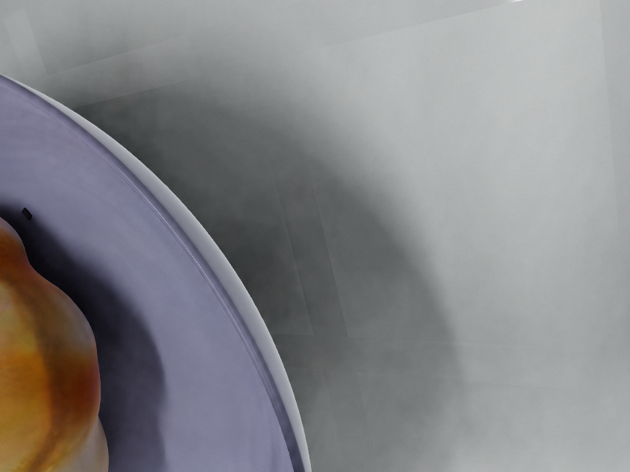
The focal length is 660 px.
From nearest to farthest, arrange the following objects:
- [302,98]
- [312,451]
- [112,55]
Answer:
[302,98]
[112,55]
[312,451]

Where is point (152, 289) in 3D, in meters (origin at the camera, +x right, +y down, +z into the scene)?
(-0.042, 0.014, 0.170)

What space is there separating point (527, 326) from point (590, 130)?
5.2 cm

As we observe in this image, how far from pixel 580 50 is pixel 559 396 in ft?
0.283

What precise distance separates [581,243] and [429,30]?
0.060 meters

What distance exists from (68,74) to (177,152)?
4.7cm

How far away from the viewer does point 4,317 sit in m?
0.154

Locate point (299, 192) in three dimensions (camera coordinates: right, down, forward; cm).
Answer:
(-0.4, -1.2, 18.6)

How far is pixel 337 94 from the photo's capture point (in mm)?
170

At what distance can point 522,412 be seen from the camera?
0.583ft

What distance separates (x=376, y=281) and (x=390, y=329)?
15 millimetres

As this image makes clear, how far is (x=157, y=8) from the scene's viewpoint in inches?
7.37

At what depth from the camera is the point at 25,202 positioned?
183mm

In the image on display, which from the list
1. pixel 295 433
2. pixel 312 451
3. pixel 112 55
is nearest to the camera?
pixel 295 433

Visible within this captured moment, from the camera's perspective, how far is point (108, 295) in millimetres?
180

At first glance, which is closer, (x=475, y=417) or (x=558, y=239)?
(x=558, y=239)

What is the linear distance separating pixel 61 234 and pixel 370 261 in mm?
86

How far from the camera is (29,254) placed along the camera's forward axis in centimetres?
19.0

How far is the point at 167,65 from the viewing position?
0.193 meters

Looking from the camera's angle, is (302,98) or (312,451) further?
(312,451)

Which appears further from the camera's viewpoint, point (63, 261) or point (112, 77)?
point (112, 77)

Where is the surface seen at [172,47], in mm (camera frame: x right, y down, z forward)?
(-41, -54, 189)

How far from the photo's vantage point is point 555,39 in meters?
0.142
